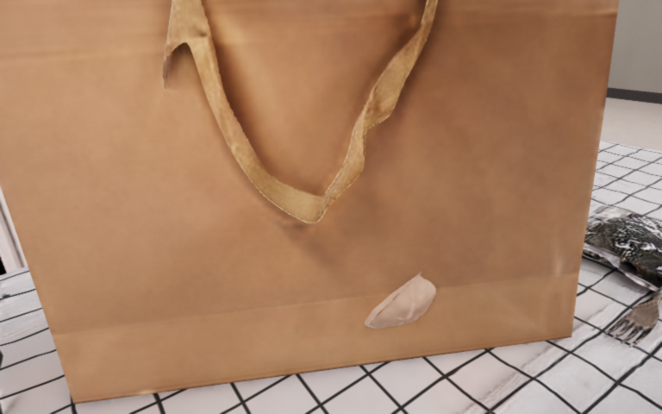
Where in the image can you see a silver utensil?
[646, 315]

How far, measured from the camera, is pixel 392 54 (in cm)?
27.0

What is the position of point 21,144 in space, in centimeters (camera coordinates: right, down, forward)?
(-18.8, -3.8, 28.2)

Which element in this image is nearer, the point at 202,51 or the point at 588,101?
the point at 202,51

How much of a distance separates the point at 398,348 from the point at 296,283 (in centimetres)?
10.1

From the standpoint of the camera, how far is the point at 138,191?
300 millimetres

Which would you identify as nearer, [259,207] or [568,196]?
[259,207]

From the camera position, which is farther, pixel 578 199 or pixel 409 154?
pixel 578 199

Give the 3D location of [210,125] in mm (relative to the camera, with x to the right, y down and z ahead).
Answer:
(-73, -50, 283)

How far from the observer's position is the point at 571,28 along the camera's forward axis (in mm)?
294

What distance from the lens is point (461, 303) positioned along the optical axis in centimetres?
36.3

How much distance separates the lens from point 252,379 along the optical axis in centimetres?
36.0

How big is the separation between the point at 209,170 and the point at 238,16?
3.72 inches

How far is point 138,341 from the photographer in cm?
33.9

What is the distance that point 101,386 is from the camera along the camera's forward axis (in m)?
0.346

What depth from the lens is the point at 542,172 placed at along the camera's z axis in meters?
0.329

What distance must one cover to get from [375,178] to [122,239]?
0.568 feet

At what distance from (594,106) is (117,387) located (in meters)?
0.398
